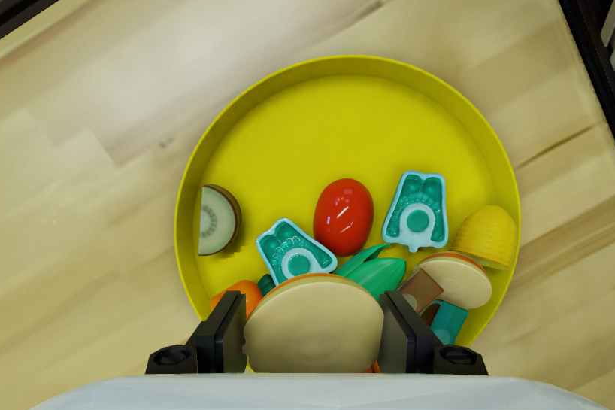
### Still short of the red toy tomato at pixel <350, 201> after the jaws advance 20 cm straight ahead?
no

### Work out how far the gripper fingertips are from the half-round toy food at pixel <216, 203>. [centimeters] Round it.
13 cm

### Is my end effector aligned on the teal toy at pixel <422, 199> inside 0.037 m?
no

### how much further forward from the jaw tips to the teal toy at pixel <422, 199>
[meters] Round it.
0.11 m

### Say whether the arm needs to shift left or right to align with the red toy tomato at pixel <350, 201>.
right

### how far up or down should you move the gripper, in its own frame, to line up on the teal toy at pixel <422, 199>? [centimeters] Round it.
up 4 cm

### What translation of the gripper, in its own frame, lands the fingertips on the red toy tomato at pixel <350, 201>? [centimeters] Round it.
right 3 cm, up 4 cm, forward 11 cm

